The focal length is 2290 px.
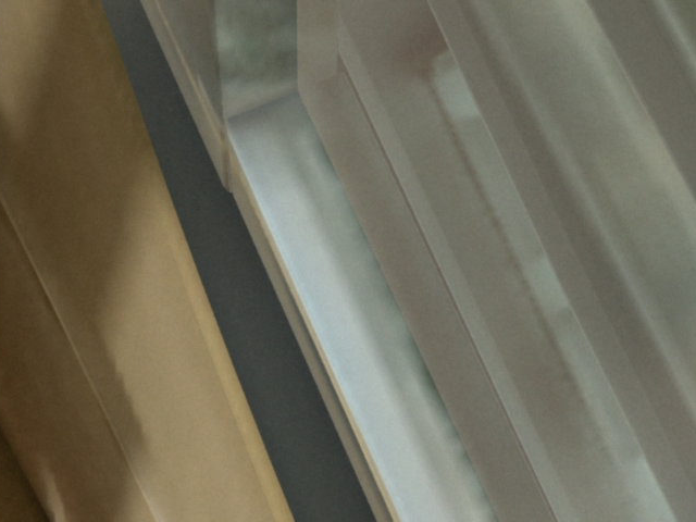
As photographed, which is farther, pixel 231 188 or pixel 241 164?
pixel 231 188

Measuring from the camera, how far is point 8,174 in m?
0.482

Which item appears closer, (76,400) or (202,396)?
(202,396)

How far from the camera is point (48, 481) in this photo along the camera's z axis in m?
0.585

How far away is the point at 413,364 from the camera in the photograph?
371 mm

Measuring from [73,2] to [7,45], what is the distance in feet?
0.174

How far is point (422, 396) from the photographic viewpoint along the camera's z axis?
369 millimetres

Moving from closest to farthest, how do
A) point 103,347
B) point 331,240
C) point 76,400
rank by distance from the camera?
point 331,240 < point 103,347 < point 76,400

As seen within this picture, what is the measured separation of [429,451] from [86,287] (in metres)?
0.112

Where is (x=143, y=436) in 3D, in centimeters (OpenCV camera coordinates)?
(-4.1, 3.5, 45.2)

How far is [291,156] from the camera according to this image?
1.256 feet

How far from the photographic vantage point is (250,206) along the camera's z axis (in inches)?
15.65

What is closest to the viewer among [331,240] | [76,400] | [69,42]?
[331,240]

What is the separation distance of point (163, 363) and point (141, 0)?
69 millimetres

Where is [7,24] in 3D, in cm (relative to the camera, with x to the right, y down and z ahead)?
(-6.7, -4.6, 44.7)

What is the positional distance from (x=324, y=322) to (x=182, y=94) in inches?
2.79

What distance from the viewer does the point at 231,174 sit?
40.9 centimetres

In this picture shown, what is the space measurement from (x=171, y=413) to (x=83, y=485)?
130mm

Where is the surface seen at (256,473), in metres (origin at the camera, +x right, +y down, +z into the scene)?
(-0.015, 0.034, 0.363)

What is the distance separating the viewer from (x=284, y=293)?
1.308 feet

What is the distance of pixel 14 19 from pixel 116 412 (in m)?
0.083

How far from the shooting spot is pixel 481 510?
0.362m

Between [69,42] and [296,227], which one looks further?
[69,42]
